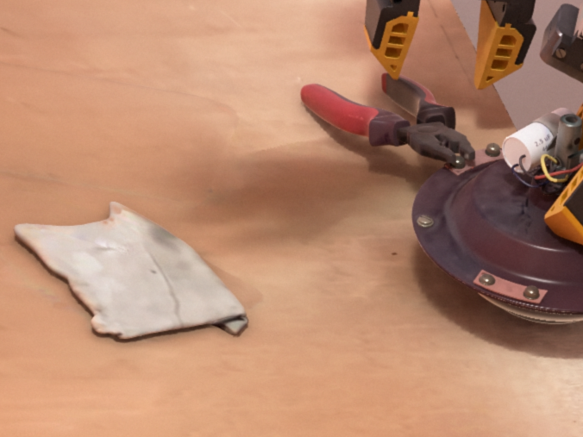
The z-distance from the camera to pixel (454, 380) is 213 cm.
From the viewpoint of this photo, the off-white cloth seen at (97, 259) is 219 cm away.
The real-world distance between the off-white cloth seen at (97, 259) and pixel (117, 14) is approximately 32 cm.
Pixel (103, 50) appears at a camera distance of 241 cm.
